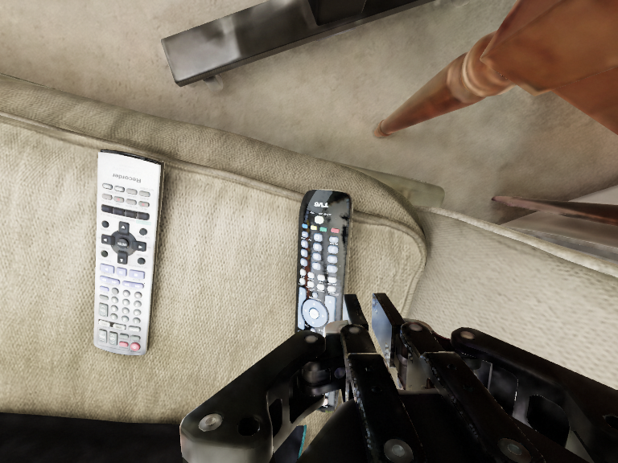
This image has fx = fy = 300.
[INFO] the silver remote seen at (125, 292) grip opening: 5.1 cm.
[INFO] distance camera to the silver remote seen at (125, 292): 26.8 cm.
